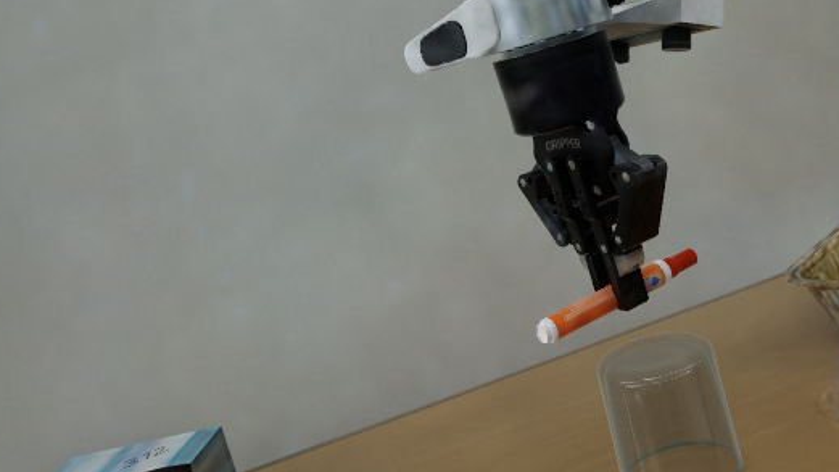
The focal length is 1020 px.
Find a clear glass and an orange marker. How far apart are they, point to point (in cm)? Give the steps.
Clear glass: pixel (662, 437), depth ≈ 64.4 cm
Orange marker: pixel (590, 311), depth ≈ 64.7 cm
Difference in the image plane ≈ 9.1 cm
Depth difference = 64.7 − 64.4 = 0.3 cm
Straight-line distance = √(difference in the image plane² + depth difference²) = √(9.1² + 0.3²) = 9.1 cm
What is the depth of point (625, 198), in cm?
61.1
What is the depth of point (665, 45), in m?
0.658
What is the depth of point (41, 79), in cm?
84.1
